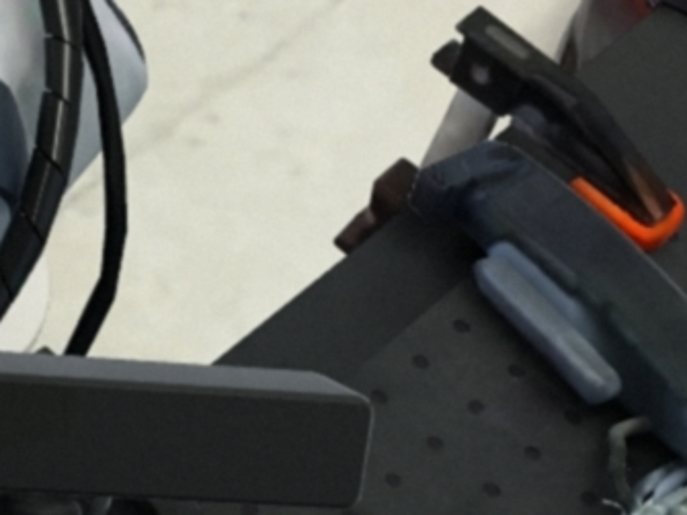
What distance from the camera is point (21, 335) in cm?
213.7

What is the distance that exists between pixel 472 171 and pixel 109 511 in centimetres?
21.4

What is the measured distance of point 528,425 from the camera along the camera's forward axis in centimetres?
174.9

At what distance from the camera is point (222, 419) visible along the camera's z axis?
1.27m

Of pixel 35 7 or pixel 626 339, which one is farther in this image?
pixel 626 339

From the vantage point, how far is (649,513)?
1706 mm

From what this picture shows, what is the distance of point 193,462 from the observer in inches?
49.87

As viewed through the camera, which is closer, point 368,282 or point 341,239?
point 368,282

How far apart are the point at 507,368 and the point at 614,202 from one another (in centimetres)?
9.4

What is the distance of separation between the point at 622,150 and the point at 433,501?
0.17 meters

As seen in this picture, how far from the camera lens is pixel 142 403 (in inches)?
49.49

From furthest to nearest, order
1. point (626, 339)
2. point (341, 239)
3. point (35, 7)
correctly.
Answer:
point (341, 239)
point (626, 339)
point (35, 7)

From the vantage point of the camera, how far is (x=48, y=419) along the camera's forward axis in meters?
1.25

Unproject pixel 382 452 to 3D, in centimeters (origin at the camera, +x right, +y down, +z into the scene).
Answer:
(1.3, 6.6, 172.0)

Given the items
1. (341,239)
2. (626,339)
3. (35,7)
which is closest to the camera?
(35,7)

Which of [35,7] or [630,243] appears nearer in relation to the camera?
[35,7]

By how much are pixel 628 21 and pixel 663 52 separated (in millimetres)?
938

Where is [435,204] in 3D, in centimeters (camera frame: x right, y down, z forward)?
(3.3, -1.9, 178.2)

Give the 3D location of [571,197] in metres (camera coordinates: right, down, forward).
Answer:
(0.081, -0.021, 1.791)

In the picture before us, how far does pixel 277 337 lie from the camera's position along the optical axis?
1.75m

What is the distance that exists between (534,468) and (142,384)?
0.50 m

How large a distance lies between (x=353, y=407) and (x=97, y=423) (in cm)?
7.1

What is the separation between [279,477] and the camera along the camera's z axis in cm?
127.8
